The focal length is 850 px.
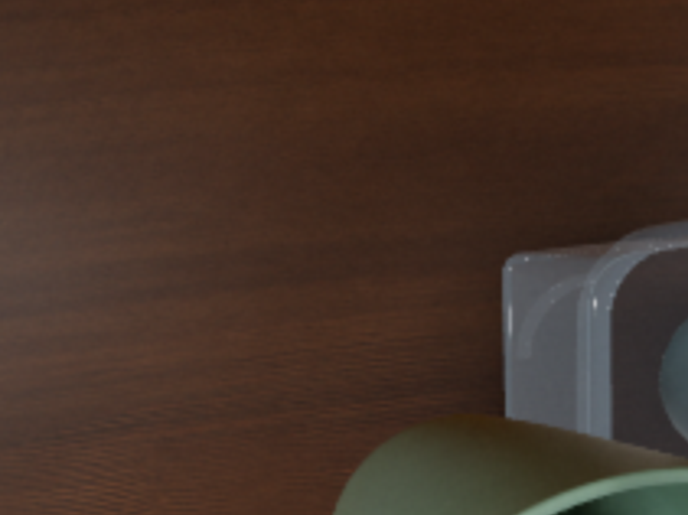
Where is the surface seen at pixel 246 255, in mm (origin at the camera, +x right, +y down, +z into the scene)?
(-33, 0, 280)

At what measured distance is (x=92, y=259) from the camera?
273 millimetres

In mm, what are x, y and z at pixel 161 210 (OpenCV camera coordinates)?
(-60, -15, 275)

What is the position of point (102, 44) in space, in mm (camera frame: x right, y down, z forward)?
(-76, -66, 269)

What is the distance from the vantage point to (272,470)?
0.940ft

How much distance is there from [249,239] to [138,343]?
50mm

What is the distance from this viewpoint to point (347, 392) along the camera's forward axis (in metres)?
0.289

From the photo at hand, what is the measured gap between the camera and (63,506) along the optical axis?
27.7 cm

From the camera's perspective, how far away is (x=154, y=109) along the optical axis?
0.894ft

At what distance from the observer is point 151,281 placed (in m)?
0.276

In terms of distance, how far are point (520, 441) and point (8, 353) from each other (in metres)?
0.201

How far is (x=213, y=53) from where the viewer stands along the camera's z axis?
0.899 feet

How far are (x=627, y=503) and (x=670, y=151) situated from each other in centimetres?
17.4

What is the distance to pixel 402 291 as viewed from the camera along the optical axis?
28.9 cm

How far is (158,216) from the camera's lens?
0.902 ft
